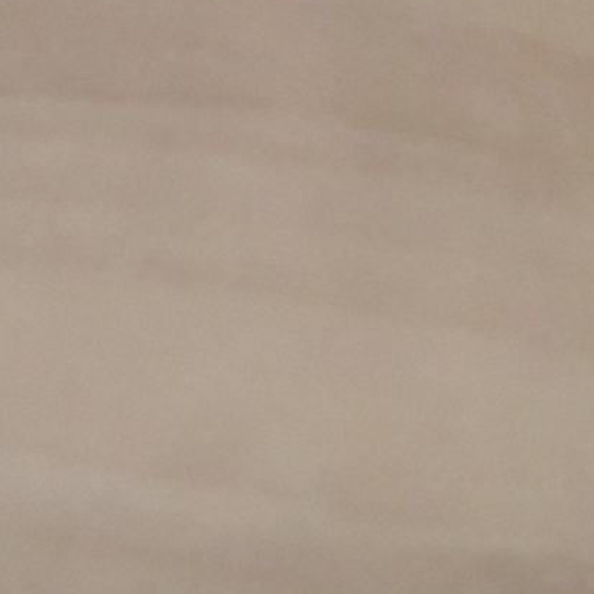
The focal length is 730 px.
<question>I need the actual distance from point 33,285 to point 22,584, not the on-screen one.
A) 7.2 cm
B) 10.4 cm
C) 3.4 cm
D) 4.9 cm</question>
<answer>C</answer>
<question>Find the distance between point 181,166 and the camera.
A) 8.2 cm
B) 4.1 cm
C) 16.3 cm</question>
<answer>A</answer>
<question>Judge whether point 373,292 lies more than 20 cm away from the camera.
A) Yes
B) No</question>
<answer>B</answer>
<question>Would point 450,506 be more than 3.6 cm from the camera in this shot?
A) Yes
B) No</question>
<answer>A</answer>
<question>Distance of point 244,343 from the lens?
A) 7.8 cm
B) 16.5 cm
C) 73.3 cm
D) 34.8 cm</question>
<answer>A</answer>
